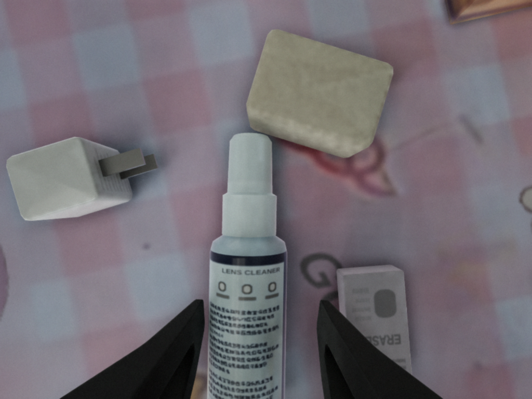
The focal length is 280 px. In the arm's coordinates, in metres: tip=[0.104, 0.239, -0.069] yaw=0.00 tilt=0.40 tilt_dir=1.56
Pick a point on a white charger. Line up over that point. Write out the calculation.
White charger: at (83, 189)
Going straight down, the gripper lands at: (261, 298)
Gap right in the image ≈ -0.064 m
Gap up in the image ≈ 0.044 m
Image right, in the arm's axes = (cos(yaw), sin(yaw)) = (cos(0.00), sin(0.00)) = (1.000, 0.000)
Image up, in the arm's axes = (-sin(yaw), cos(yaw)) = (0.000, 1.000)
Move = gap right * image right + gap up * image up = -0.064 * (1.000, 0.000) + 0.044 * (0.000, 1.000) = (-0.064, 0.044) m
New position = tip + move = (0.104, 0.239) + (-0.064, 0.044) = (0.040, 0.283) m
Distance to move = sqrt((-0.064)^2 + 0.044^2) = 0.078 m
Lined up before the move (within 0.02 m)? 0.078 >= 0.02, so no
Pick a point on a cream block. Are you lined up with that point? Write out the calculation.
Cream block: at (316, 102)
Going straight down, the gripper lands at: (261, 298)
Gap right in the image ≈ 0.016 m
Gap up in the image ≈ 0.078 m
Image right, in the arm's axes = (cos(yaw), sin(yaw)) = (cos(0.00), sin(0.00)) = (1.000, 0.000)
Image up, in the arm's axes = (-sin(yaw), cos(yaw)) = (0.000, 1.000)
Move = gap right * image right + gap up * image up = 0.016 * (1.000, 0.000) + 0.078 * (0.000, 1.000) = (0.016, 0.078) m
New position = tip + move = (0.104, 0.239) + (0.016, 0.078) = (0.120, 0.317) m
Distance to move = sqrt(0.016^2 + 0.078^2) = 0.080 m
Lined up (within 0.02 m)? 0.080 >= 0.02, so no
